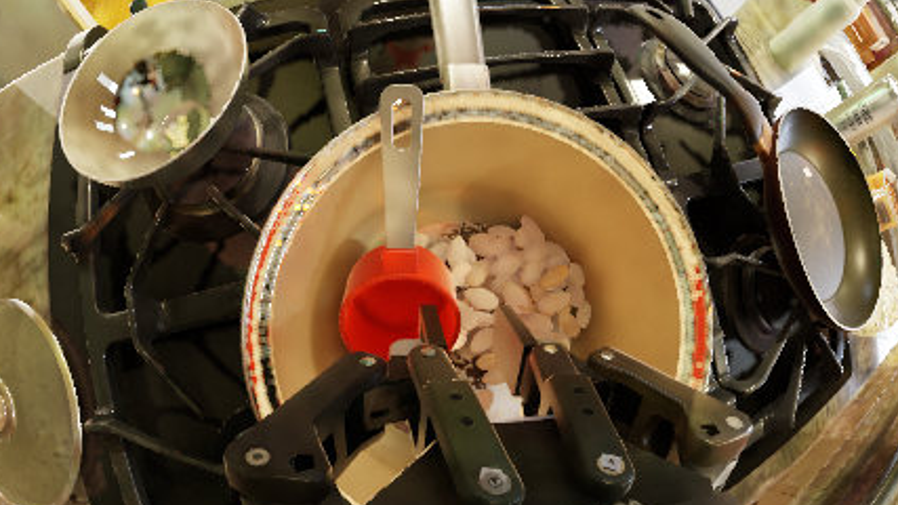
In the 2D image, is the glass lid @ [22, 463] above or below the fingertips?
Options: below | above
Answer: below
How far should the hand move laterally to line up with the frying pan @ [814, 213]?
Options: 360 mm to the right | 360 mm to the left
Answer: 360 mm to the right
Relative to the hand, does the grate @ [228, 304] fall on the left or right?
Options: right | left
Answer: left
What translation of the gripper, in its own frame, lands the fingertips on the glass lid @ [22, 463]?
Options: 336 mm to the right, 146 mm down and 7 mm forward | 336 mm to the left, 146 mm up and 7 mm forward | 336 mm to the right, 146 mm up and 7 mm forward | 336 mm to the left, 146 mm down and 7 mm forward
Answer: 336 mm to the left, 146 mm down and 7 mm forward
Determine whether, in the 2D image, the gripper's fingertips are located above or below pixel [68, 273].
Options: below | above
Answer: below
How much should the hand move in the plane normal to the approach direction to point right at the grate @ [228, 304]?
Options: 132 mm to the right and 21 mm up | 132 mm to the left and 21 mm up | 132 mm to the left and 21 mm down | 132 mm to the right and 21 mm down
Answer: 132 mm to the left and 21 mm down
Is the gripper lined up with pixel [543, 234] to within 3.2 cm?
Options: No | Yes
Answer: No
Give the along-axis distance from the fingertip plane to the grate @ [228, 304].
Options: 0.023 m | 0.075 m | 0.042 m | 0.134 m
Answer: 0.075 m
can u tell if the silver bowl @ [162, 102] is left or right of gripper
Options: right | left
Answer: left
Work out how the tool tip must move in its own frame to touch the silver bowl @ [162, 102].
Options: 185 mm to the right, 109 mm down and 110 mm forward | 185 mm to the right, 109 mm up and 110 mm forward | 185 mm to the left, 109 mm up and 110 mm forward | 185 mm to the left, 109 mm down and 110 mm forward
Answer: 185 mm to the left, 109 mm up and 110 mm forward
